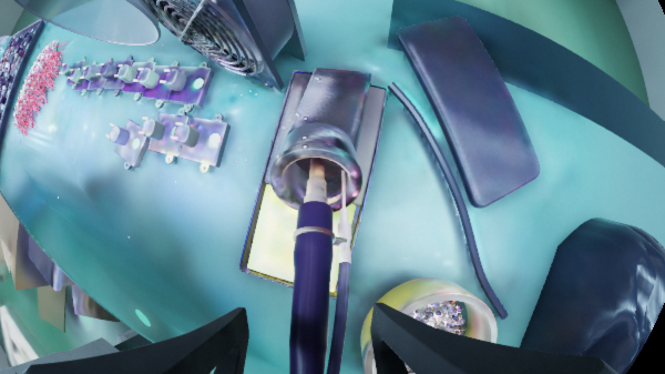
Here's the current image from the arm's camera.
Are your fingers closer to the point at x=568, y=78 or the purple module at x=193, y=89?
Pretty sure it's the purple module at x=193, y=89.

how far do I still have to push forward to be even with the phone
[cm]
I'd say 10.0 cm.

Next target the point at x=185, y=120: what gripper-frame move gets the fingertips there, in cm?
Looks like 10.3 cm left, 8.1 cm up and 12.5 cm forward.

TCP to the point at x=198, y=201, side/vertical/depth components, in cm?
I'd say 8.8 cm left, 1.6 cm up and 11.4 cm forward.

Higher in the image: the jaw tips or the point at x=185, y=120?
In the image, the point at x=185, y=120 appears higher than the jaw tips.

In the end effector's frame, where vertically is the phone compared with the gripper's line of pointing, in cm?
Estimate: 10.2 cm up.

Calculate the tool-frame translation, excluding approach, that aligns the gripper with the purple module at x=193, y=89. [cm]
The in-plane displacement from the gripper axis to the purple module at x=193, y=89 amounts to 10.0 cm left and 10.8 cm up.

